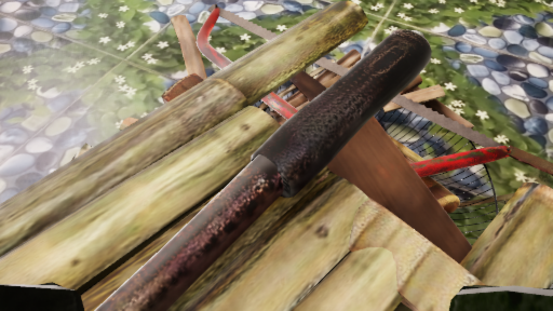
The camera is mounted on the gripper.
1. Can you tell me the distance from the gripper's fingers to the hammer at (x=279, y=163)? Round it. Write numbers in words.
nine centimetres
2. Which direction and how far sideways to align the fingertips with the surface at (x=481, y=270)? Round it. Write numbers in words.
right nine centimetres
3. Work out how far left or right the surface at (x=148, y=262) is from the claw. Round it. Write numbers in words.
left four centimetres
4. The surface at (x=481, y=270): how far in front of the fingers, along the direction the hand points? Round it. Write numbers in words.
eight centimetres
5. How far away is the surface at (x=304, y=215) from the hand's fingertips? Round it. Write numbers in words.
nine centimetres
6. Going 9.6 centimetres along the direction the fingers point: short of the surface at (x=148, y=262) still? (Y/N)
N
